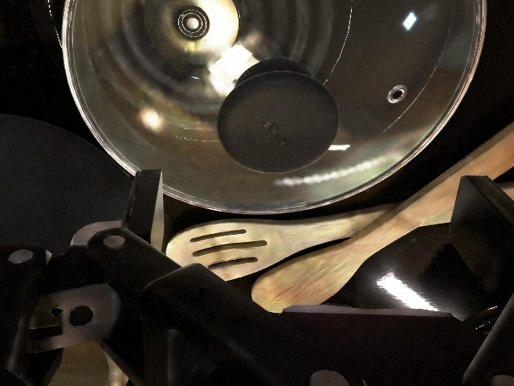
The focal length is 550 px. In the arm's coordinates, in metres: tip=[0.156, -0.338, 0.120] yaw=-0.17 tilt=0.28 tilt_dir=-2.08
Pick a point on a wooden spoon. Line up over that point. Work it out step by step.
Wooden spoon: pixel (491, 157)
Going straight down, the gripper lands at: (296, 80)
Error right in the picture ≈ 0.126 m
Error up in the picture ≈ -0.083 m
Picture right, in the arm's axes = (cos(yaw), sin(yaw)) = (cos(-0.17), sin(-0.17)) = (0.986, -0.169)
Picture up, in the arm's axes = (-sin(yaw), cos(yaw)) = (0.169, 0.986)
Move = error right * picture right + error up * picture up = 0.126 * (0.986, -0.169) + (-0.083) * (0.169, 0.986) = (0.110, -0.103) m
Goal = tip + move = (0.156, -0.338) + (0.110, -0.103) = (0.266, -0.441) m
Distance to move = sqrt(0.110^2 + (-0.103)^2) = 0.151 m
Lined up before moving (within 0.02 m)? 0.151 >= 0.02, so no
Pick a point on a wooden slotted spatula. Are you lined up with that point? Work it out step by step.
Wooden slotted spatula: pixel (201, 236)
Going straight down, the gripper lands at: (296, 80)
Error right in the picture ≈ -0.046 m
Error up in the picture ≈ -0.186 m
Picture right, in the arm's axes = (cos(yaw), sin(yaw)) = (cos(-0.17), sin(-0.17)) = (0.986, -0.169)
Picture up, in the arm's axes = (-sin(yaw), cos(yaw)) = (0.169, 0.986)
Move = error right * picture right + error up * picture up = -0.046 * (0.986, -0.169) + (-0.186) * (0.169, 0.986) = (-0.077, -0.176) m
Goal = tip + move = (0.156, -0.338) + (-0.077, -0.176) = (0.079, -0.514) m
Distance to move = sqrt((-0.077)^2 + (-0.176)^2) = 0.192 m
Lined up (within 0.02 m)? 0.192 >= 0.02, so no
